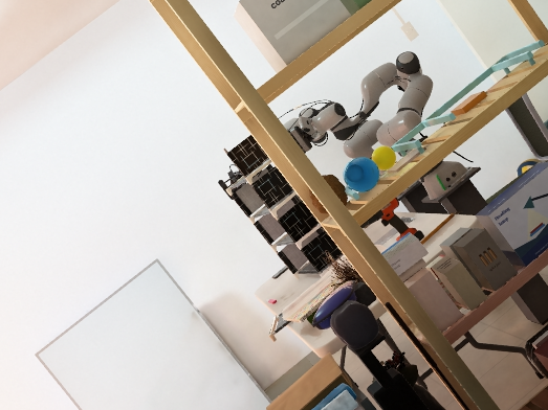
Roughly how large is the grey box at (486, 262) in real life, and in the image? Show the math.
Physical span: about 19.2 cm
Opposite edges: (466, 234), (503, 284)
Apparent span = sqrt((503 - 466)^2 + (284 - 234)^2) = 62 px
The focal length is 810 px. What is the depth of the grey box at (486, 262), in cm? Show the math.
Depth = focal length * physical span / apparent span = 810 * 19.2 / 62 = 250.8 cm
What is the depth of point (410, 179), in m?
2.420
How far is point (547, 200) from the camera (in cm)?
249.3
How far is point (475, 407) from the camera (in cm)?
279.4
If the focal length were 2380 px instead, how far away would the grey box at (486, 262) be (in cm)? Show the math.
Depth = focal length * physical span / apparent span = 2380 * 19.2 / 62 = 737.0 cm
